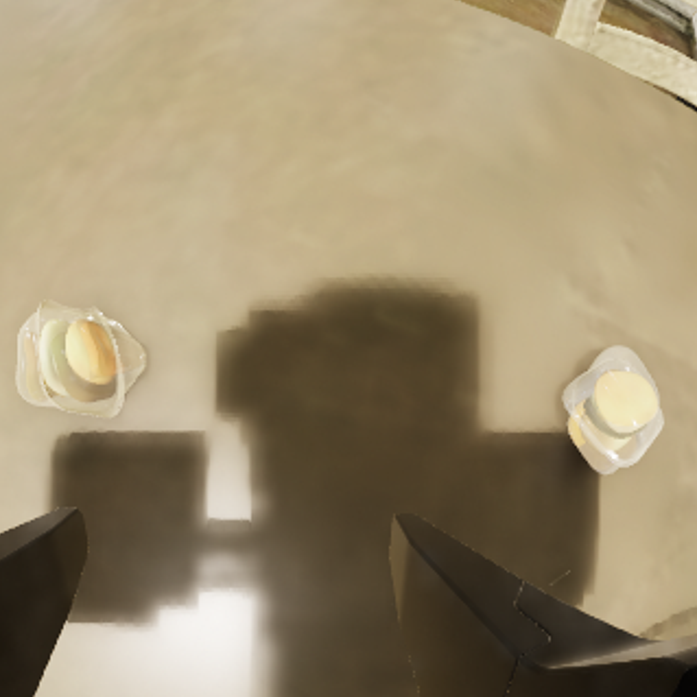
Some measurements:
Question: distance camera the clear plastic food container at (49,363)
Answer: approximately 15.0 cm

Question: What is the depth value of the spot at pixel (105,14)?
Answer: approximately 23.7 cm

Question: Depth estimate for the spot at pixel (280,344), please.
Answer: approximately 19.3 cm

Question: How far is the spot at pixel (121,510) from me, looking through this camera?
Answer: approximately 17.0 cm

